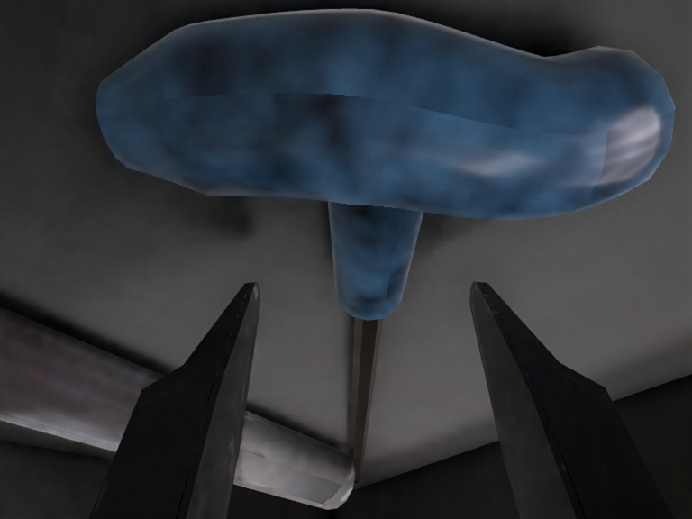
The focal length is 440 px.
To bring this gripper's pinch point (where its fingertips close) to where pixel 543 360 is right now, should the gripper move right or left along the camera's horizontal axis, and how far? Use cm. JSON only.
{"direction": "right", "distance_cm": 3.0}

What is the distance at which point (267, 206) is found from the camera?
0.108m

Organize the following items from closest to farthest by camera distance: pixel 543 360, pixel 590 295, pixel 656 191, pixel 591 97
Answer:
pixel 591 97
pixel 543 360
pixel 656 191
pixel 590 295

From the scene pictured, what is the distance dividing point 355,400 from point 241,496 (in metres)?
0.188

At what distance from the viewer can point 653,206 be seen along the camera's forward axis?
106 mm

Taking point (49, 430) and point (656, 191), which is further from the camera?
point (49, 430)

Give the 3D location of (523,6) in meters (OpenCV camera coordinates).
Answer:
(0.029, -0.042, 0.073)

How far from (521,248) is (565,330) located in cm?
5.0

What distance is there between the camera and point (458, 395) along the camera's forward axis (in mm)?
192

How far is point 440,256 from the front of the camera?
0.398 feet

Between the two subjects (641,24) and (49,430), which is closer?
(641,24)

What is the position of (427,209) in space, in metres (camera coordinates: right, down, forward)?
(0.012, -0.008, 0.066)

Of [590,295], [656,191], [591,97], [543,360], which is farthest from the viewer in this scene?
[590,295]

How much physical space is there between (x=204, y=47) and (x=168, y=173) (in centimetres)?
2.0

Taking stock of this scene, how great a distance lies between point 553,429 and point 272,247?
0.261ft

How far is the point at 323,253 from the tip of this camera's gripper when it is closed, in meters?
0.022

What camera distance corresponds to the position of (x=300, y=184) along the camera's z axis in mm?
65

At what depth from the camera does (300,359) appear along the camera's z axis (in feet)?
0.553

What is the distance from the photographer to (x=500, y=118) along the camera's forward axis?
0.055 metres

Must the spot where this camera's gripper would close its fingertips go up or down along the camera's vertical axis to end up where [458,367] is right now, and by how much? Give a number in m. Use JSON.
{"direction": "down", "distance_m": 0.036}

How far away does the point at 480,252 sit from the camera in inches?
4.71

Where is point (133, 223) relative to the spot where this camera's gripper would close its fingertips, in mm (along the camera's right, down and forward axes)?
(-59, -15, 10)

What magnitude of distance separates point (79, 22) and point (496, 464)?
0.816 feet

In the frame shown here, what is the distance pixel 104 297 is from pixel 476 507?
0.686 feet

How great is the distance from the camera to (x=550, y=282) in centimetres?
12.9

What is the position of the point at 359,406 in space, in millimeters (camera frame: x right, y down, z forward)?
(6, 59, 175)

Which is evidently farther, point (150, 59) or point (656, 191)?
point (656, 191)
